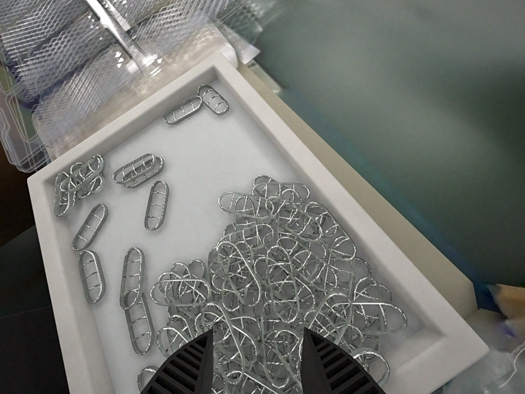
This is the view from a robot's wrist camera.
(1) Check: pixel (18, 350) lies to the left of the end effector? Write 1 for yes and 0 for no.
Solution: 1
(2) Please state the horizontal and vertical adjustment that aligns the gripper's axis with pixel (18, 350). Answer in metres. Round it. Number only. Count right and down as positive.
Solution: [-0.34, 0.23]
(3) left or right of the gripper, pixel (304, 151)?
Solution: right
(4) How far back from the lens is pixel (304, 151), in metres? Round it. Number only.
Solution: 0.21
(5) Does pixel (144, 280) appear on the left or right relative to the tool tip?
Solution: left
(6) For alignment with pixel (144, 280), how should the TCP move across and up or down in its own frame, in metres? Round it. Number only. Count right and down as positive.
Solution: [-0.11, 0.05]
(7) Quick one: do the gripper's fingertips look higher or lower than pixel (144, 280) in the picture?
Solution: lower
